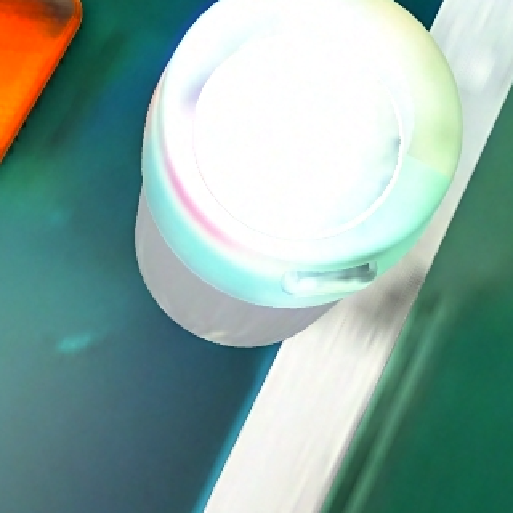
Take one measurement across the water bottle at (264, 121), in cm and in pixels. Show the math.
True span ~ 8.3 cm
Opposite edges: (166, 67), (434, 216)
Span in pixels = sqrt((434 - 166)**2 + (216 - 67)**2) = 307 px
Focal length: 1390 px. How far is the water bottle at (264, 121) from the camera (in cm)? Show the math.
Depth = focal length * true span / span in pixels = 1390 * 8.3 / 307 = 37.6 cm
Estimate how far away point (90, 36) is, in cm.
57.2
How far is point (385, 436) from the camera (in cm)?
53.3
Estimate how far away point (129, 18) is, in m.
0.575
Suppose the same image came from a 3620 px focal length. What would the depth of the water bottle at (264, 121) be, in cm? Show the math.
Depth = focal length * true span / span in pixels = 3620 * 8.3 / 307 = 97.9 cm
